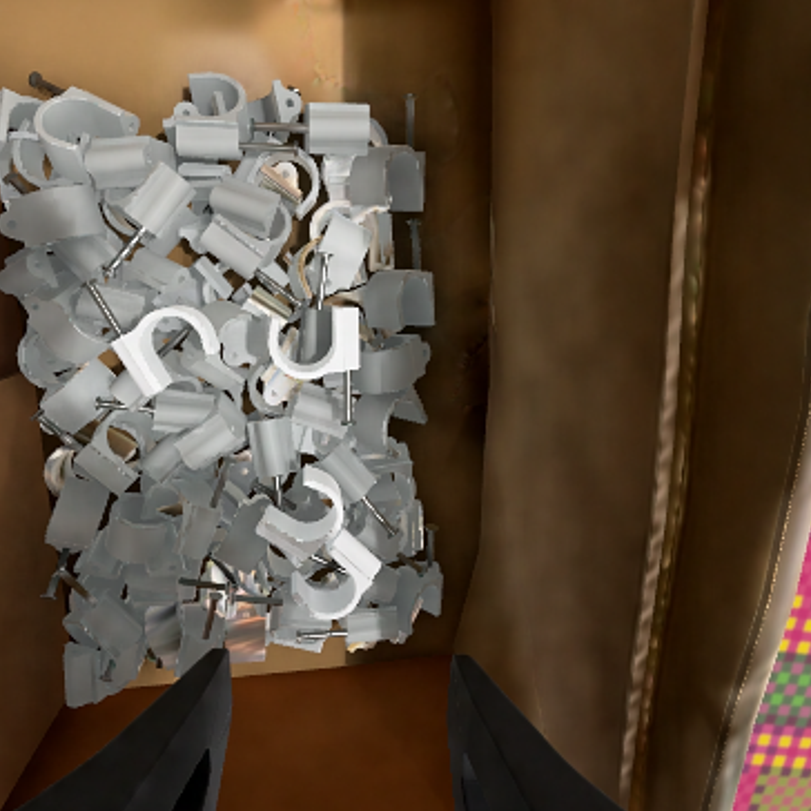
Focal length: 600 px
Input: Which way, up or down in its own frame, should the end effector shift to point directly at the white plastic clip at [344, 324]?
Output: Up
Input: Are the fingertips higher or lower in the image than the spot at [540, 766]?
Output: Higher
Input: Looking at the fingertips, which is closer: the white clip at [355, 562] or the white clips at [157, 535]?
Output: The white clip
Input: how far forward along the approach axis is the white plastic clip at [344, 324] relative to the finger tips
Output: Around 64 mm
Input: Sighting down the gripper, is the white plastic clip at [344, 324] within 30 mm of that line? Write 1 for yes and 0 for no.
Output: 0
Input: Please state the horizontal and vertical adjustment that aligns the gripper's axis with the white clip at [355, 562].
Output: 2 mm to the right, then 15 mm down
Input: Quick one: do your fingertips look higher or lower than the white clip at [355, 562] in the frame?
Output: Lower
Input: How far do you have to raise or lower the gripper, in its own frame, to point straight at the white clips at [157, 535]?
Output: 12 mm down
